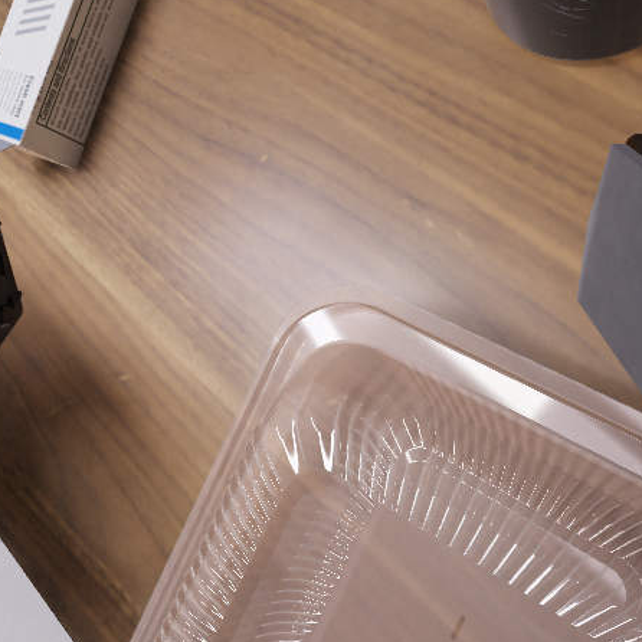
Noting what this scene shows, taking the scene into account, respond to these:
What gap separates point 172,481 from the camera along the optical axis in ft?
0.792

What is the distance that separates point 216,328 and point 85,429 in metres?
0.070

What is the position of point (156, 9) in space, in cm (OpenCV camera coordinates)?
(-6.9, -13.1, 27.2)

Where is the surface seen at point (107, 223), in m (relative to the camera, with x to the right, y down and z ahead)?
(-0.088, -0.040, 0.269)

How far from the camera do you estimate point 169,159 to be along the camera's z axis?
0.260 m

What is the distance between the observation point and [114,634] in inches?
9.61

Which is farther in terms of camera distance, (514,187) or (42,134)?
(42,134)

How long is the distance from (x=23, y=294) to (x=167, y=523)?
0.120m

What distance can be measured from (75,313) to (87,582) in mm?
104

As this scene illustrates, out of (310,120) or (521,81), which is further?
(310,120)

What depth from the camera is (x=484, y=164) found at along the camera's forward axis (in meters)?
0.206

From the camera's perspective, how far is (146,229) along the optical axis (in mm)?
261

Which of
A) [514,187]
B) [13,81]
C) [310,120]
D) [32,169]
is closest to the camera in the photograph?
[514,187]

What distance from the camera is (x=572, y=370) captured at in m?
0.189

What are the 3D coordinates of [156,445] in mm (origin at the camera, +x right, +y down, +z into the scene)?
(-61, 46, 246)

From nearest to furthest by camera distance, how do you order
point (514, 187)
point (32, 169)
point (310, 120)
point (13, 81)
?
1. point (514, 187)
2. point (310, 120)
3. point (13, 81)
4. point (32, 169)

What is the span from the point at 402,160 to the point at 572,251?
0.063 metres

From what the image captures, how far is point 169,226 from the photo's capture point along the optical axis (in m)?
0.256

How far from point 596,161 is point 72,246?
20.5 centimetres

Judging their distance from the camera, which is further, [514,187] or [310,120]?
[310,120]

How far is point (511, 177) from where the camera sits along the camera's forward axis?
202 mm

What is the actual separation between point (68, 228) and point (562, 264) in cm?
19.9

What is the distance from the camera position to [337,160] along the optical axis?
22.9 cm
